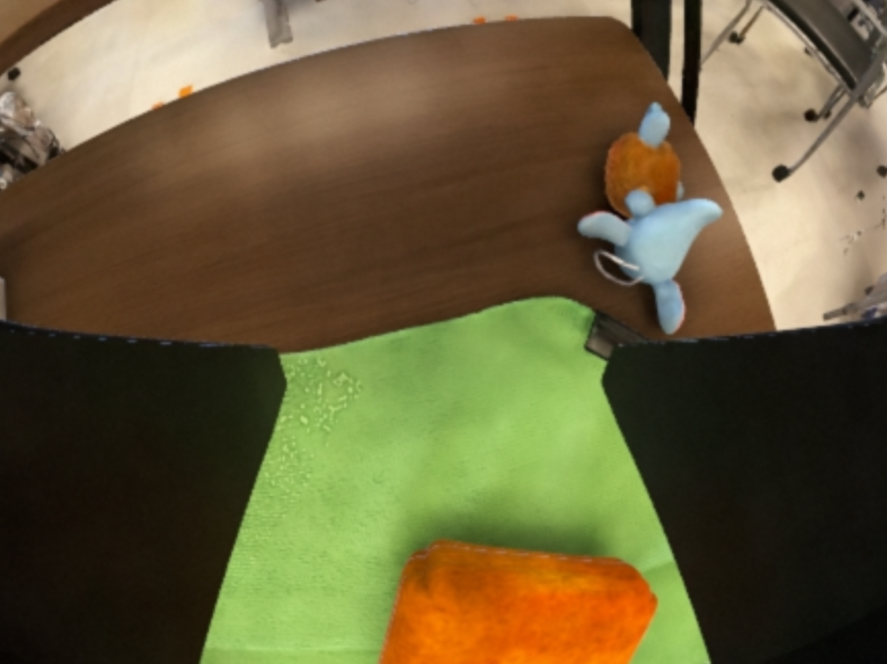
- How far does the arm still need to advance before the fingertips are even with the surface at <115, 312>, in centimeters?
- Roughly 9 centimeters.
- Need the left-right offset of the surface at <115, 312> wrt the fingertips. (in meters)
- 0.18 meters left.
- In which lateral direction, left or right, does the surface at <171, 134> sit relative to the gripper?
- Left.
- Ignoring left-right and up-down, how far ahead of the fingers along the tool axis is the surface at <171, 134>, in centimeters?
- Roughly 17 centimeters.
